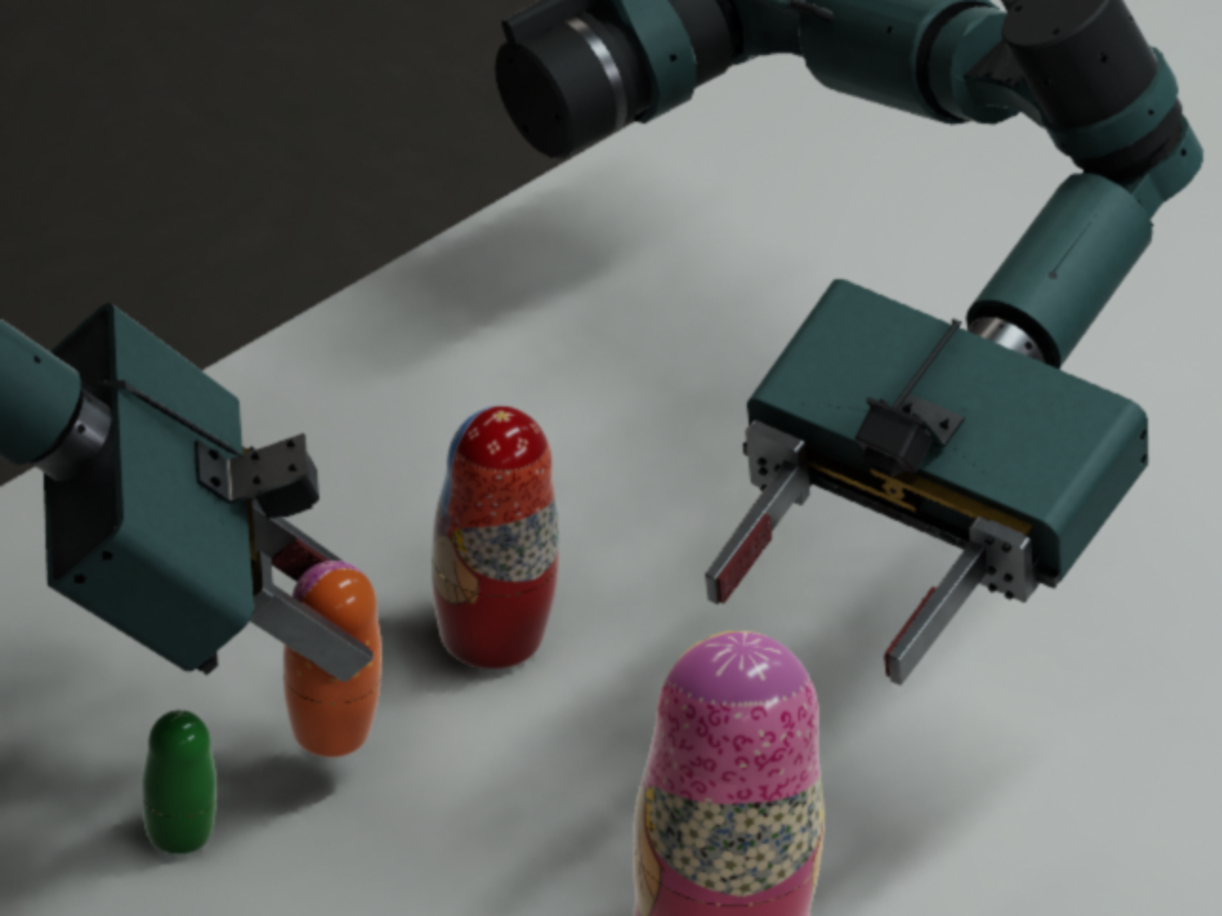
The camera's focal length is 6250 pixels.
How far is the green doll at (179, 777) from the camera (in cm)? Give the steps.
Actual span ≈ 4.7 cm
Endpoints: (179, 710), (179, 816)
Apparent span = 816 - 710 = 106 px
Depth = focal length * actual span / apparent span = 6250 * 4.7 / 106 = 277.1 cm
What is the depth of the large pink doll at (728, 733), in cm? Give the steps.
Actual span ≈ 11.5 cm
Endpoints: (728, 630), (728, 904)
Apparent span = 904 - 630 = 274 px
Depth = focal length * actual span / apparent span = 6250 * 11.5 / 274 = 262.3 cm
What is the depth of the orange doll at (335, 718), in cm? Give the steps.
Actual span ≈ 3.6 cm
Endpoints: (289, 716), (374, 720)
Apparent span = sqrt((374 - 289)^2 + (720 - 716)^2) = 85 px
Depth = focal length * actual span / apparent span = 6250 * 3.6 / 85 = 264.7 cm
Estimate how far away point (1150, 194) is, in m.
2.70
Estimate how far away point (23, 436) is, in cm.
253.6
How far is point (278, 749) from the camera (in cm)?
271.5
